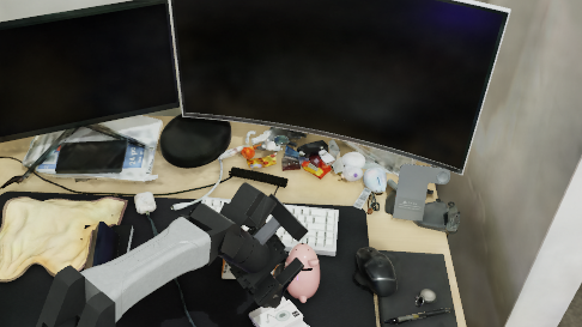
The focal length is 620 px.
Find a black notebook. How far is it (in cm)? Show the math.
Position in the image: (405, 264)
Endpoints: (377, 302), (451, 291)
Size in pixels = sqrt((451 - 377)**2 + (302 - 291)**2) = 75 px
Actual size ~ 15.8 cm
Depth = focal length * actual size / size in pixels = 620 * 15.8 / 75 = 130.6 cm
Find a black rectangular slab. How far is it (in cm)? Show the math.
Position in the image: (79, 157)
Endpoints: (58, 156), (125, 156)
Size in pixels = 125 - 58 = 67 px
Actual size ~ 17.1 cm
Depth = focal length * actual size / size in pixels = 620 * 17.1 / 67 = 158.2 cm
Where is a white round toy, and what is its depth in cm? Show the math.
Position in the image: (358, 161)
Endpoints: (331, 167), (362, 167)
Size in pixels = 362 - 331 = 31 px
Actual size ~ 7.7 cm
Depth = focal length * actual size / size in pixels = 620 * 7.7 / 31 = 154.0 cm
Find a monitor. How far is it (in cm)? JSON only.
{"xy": [73, 54], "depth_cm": 142.2}
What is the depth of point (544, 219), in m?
1.187
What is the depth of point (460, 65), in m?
1.276
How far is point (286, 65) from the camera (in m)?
1.451
